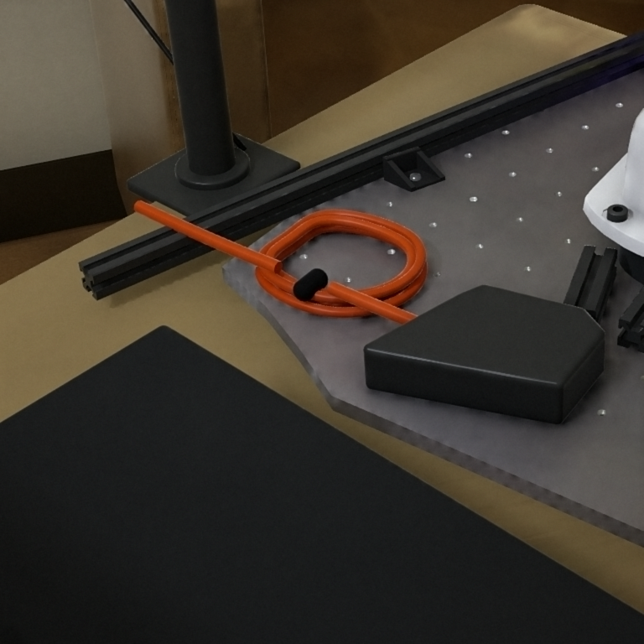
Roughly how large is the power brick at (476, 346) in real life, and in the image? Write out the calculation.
Real span ≈ 12.2 cm
Edge pixels: (392, 330), (603, 370)
Span in pixels = √((603 - 392)² + (370 - 330)²) = 215 px
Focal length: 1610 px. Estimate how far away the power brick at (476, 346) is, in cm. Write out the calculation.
Distance = focal length · real span / span in pixels = 1610 · 12.2 / 215 = 91.4 cm
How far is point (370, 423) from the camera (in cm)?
91.9
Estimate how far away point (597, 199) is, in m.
1.007
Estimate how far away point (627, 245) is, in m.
0.975
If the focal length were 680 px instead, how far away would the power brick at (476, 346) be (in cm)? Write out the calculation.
Distance = focal length · real span / span in pixels = 680 · 12.2 / 215 = 38.6 cm
